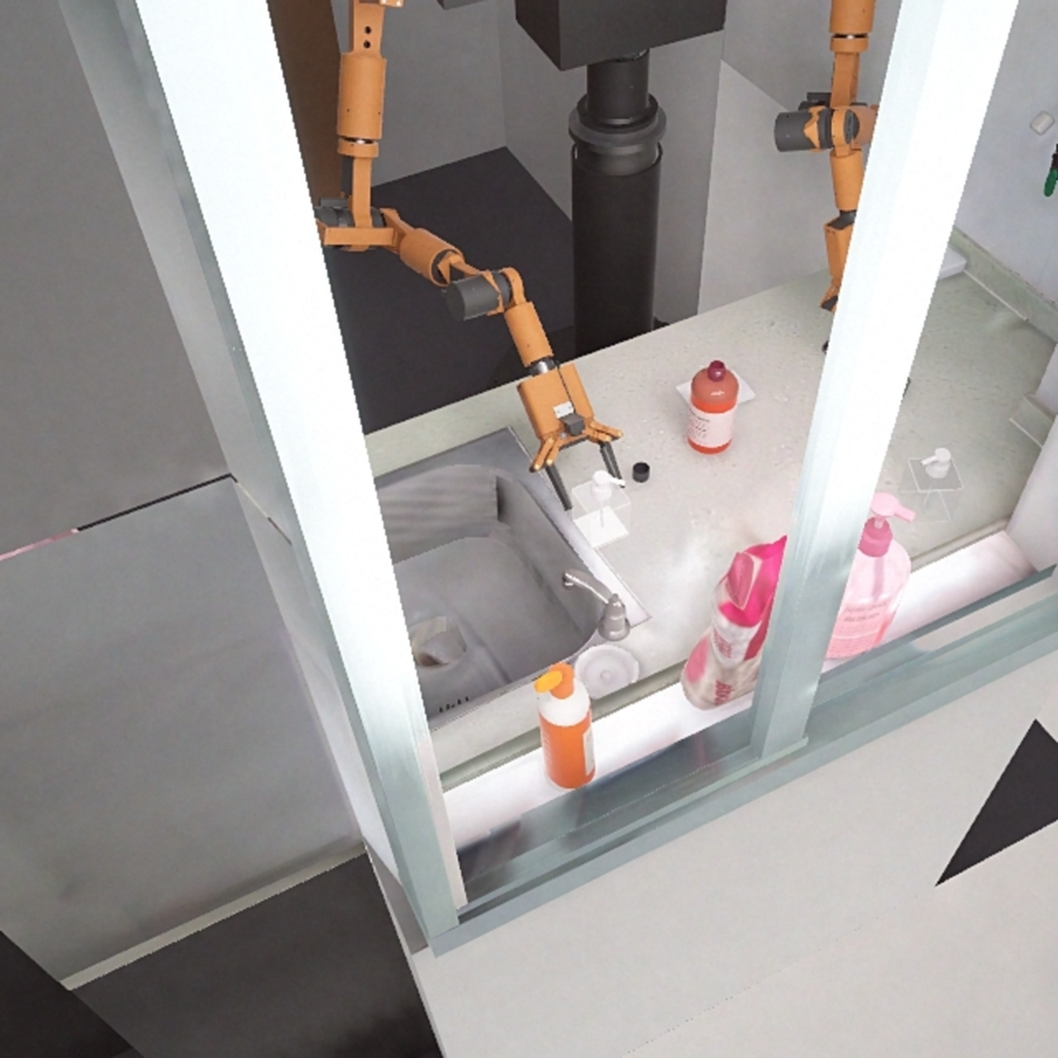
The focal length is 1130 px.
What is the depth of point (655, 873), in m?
1.365
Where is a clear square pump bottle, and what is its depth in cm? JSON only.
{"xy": [614, 516], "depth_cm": 156.5}
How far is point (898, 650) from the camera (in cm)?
132.3
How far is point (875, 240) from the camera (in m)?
0.724
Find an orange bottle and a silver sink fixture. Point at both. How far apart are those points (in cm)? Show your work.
Orange bottle: pixel (719, 415), depth ≈ 164.1 cm
Silver sink fixture: pixel (614, 625), depth ≈ 148.7 cm
Gap across the image ≈ 33.6 cm
Depth gap = 164.1 - 148.7 = 15.4 cm
Total distance = sqrt(gap across the image^2 + depth gap^2) = sqrt(33.6^2 + 15.4^2) = 37.0 cm
